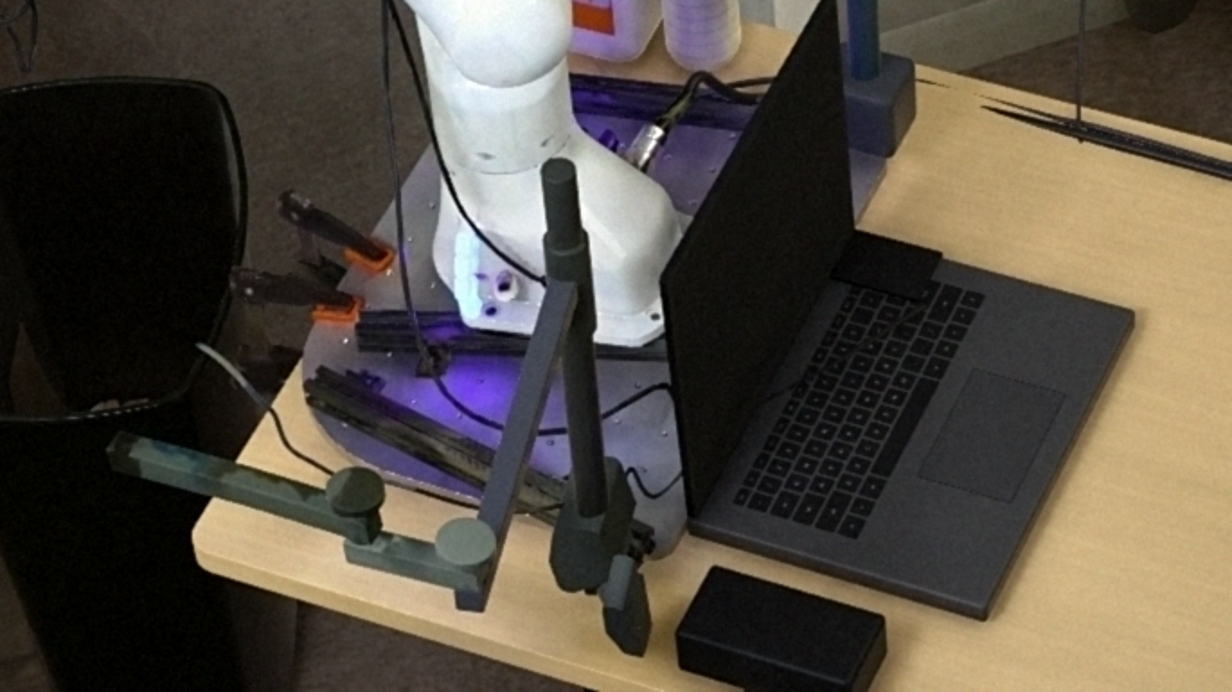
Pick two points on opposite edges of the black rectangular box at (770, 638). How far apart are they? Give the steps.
True size: about 15.1 cm
Opposite edges: (685, 613), (877, 671)
Size in the image = sqrt((877 - 685)^2 + (671 - 613)^2) = 201 px
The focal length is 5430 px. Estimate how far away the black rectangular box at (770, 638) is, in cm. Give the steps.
Distance from the camera = focal length * true size / size in the image = 5430 * 15.1 / 201 = 407.9 cm
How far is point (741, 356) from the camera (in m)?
4.22
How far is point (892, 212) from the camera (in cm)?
445.7
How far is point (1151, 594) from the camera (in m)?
4.15
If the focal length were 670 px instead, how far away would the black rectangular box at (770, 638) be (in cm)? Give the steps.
Distance from the camera = focal length * true size / size in the image = 670 * 15.1 / 201 = 50.3 cm
